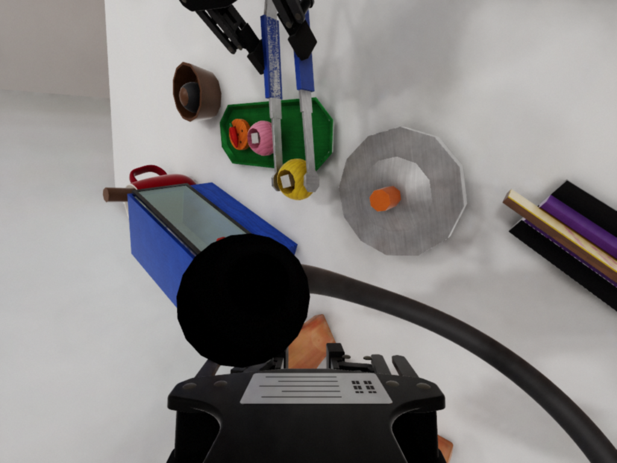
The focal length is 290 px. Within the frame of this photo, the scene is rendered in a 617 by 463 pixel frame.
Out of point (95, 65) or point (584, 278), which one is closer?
point (584, 278)

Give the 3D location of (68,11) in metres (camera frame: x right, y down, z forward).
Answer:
(-0.803, -0.736, 0.958)

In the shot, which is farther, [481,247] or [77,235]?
[77,235]

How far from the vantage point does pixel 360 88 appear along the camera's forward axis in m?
0.25

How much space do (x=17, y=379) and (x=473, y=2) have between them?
60.9 cm

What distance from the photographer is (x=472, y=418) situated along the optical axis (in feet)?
0.85

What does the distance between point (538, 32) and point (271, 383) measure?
9.42 inches

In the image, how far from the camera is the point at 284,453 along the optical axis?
63 mm

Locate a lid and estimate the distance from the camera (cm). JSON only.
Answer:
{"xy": [387, 198], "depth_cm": 20.9}

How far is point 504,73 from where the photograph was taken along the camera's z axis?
18.6 cm

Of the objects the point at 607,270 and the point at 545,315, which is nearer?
the point at 607,270

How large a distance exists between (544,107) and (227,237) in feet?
0.77

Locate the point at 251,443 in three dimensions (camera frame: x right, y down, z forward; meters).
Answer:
(-0.013, 0.049, 0.067)

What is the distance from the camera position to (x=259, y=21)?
0.30 m

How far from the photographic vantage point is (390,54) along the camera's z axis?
0.23m

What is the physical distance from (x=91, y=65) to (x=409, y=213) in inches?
54.48

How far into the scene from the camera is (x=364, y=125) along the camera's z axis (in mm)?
255

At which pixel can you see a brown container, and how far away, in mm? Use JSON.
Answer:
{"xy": [208, 91], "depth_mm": 347}

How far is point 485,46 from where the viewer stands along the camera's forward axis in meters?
0.19

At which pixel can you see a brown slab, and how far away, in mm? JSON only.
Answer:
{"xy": [528, 212], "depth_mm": 126}
